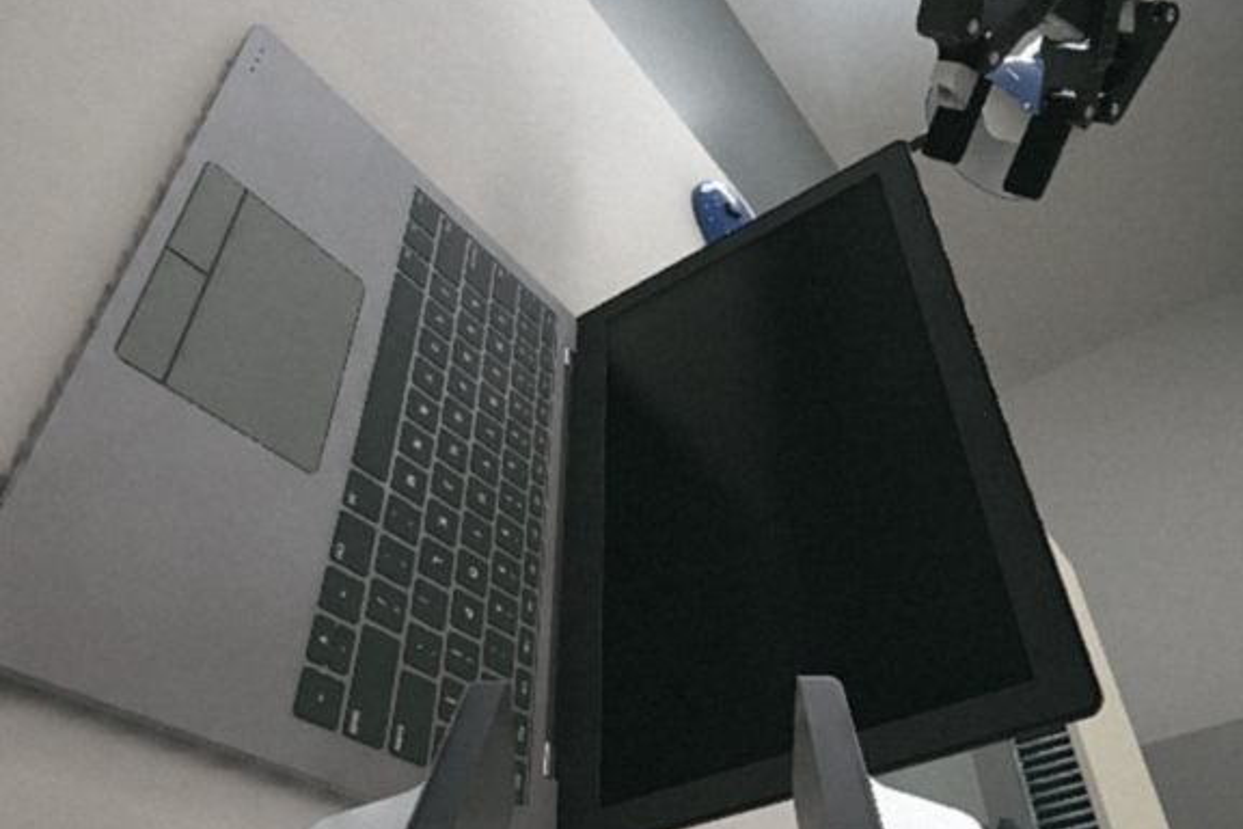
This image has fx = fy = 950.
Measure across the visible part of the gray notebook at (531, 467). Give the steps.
True span ≈ 30.9 cm
Endpoints: (62, 382), (1057, 562)
Span in the image = √((1057 − 62)² + (562 − 382)²) = 1011 px
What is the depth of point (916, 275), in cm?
41.2
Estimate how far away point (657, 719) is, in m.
0.362
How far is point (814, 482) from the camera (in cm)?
38.2
